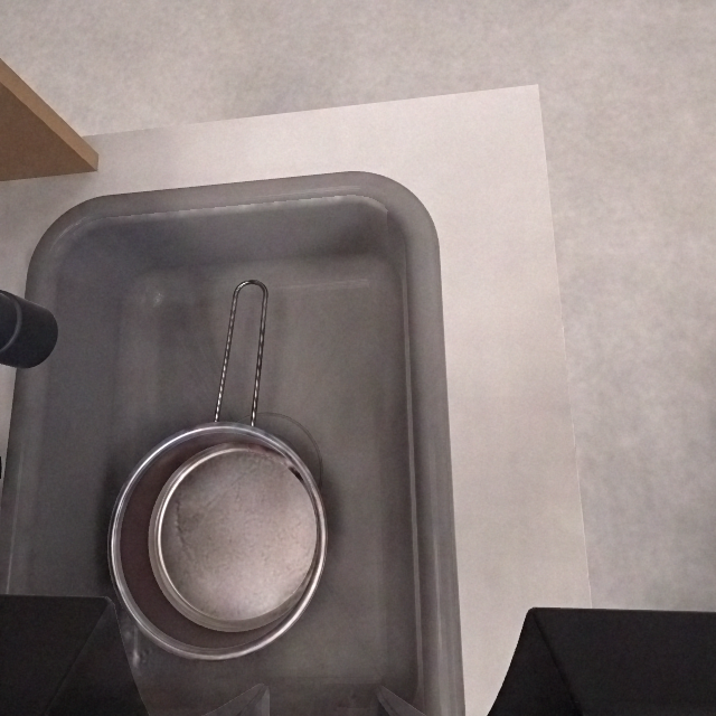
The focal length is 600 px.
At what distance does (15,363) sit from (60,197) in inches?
5.86

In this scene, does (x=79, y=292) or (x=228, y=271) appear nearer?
(x=79, y=292)

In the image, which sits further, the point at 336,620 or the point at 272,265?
the point at 272,265

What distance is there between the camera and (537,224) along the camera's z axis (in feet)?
0.797

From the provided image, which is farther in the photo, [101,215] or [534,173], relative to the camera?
[101,215]

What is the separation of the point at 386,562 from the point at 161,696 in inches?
4.73

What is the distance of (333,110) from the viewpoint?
269mm

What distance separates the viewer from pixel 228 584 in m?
0.285

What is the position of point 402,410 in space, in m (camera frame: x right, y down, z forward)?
(0.021, 0.025, 0.286)

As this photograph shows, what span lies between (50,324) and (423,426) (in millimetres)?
129

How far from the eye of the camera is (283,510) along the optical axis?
0.289m

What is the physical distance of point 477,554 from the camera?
0.716ft

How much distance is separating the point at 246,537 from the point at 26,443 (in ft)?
0.346

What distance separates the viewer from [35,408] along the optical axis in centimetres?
25.2

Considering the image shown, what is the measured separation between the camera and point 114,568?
0.265 metres

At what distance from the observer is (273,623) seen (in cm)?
26.5

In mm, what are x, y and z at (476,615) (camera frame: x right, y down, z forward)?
(42, 91, 214)
